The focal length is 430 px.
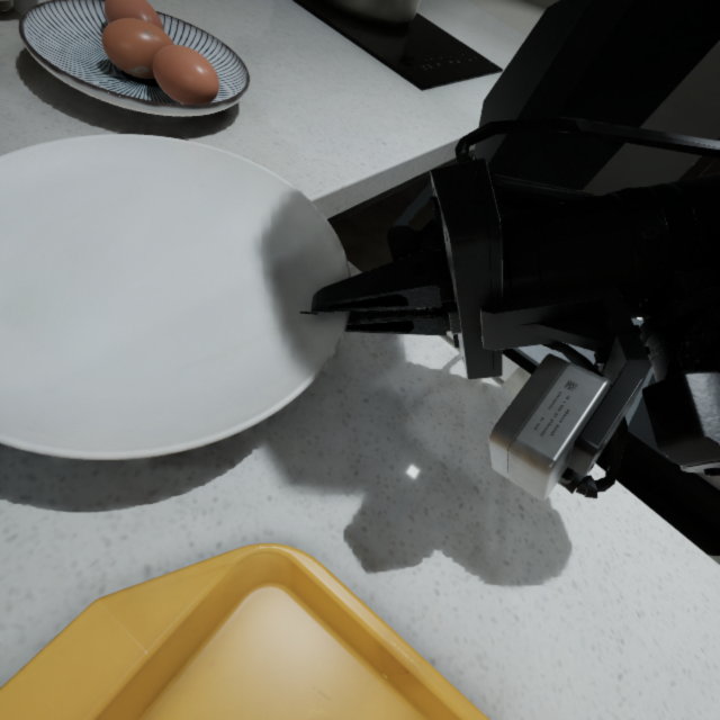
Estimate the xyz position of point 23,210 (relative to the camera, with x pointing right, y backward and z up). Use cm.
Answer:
(-17.4, -22.1, 7.7)

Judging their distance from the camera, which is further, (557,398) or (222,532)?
(222,532)

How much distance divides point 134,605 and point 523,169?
0.322m

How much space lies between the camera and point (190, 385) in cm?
19.5

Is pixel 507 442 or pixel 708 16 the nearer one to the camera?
pixel 507 442

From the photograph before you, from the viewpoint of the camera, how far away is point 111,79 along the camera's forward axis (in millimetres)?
373

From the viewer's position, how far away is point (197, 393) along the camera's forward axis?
19.3 centimetres

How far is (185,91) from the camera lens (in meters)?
0.356

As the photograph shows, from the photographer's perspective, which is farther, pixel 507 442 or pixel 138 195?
pixel 138 195

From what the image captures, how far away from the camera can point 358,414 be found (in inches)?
10.58

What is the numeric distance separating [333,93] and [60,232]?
419 mm

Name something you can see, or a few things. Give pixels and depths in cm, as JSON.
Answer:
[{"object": "brown egg", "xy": [134, 59], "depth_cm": 36.2}]

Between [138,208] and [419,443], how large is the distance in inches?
8.51

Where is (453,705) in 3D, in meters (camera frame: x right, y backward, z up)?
(0.040, -0.182, -0.147)

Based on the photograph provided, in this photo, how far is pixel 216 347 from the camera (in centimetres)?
20.9

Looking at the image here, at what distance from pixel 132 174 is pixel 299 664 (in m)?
0.272

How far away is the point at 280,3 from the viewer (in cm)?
64.8

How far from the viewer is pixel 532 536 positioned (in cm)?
25.9
